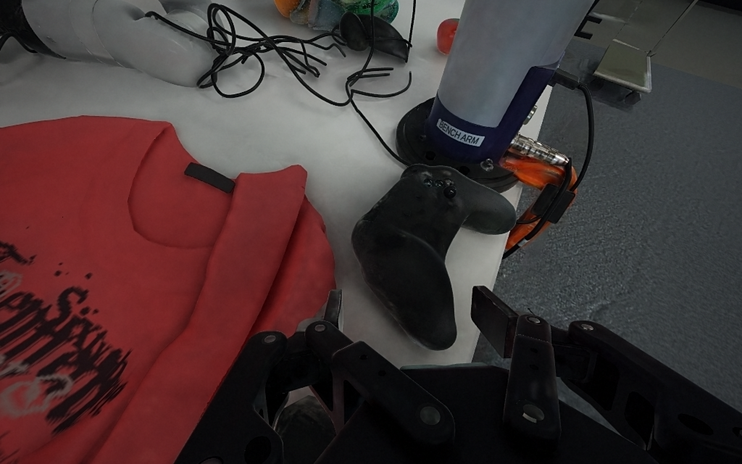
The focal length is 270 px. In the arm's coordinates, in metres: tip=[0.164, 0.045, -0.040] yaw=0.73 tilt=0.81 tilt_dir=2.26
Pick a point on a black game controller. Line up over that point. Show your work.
Black game controller: pixel (412, 267)
Where the gripper would land: (398, 306)
Gap right in the picture ≈ 0.008 m
Gap up in the picture ≈ 0.017 m
Picture right, in the arm's axes = (cos(yaw), sin(yaw)) = (cos(0.73), sin(0.73)) = (0.745, 0.667)
Picture up, in the arm's axes = (-sin(yaw), cos(yaw)) = (-0.667, 0.745)
Move = gap right × picture right + gap up × picture up = 0.008 × (0.745, 0.667) + 0.017 × (-0.667, 0.745) = (-0.005, 0.018) m
Goal = tip + move = (0.164, 0.045) + (-0.005, 0.018) = (0.159, 0.063) m
Distance to move = √((-0.005)² + 0.018²) = 0.019 m
Lined up before moving (within 0.02 m)? 0.019 < 0.02, so yes
